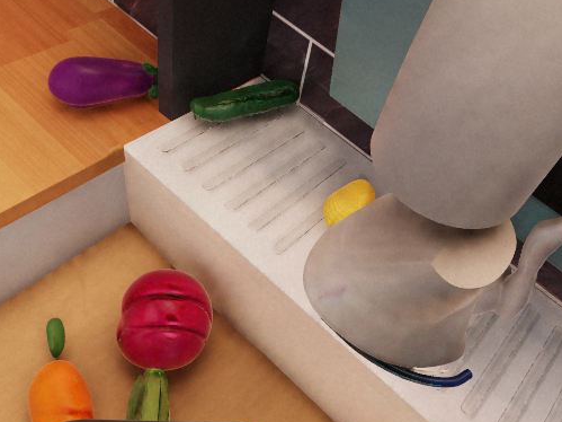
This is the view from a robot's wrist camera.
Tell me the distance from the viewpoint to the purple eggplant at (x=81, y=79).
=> Roughly 31.0cm from the viewpoint.
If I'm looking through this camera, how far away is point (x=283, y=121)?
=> It's about 35.6cm away.
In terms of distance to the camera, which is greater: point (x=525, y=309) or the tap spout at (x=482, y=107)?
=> It would be point (x=525, y=309).
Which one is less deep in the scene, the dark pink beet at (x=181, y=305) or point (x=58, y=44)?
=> Looks like the dark pink beet at (x=181, y=305).
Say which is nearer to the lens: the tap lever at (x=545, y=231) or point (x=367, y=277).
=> Pretty sure it's point (x=367, y=277).
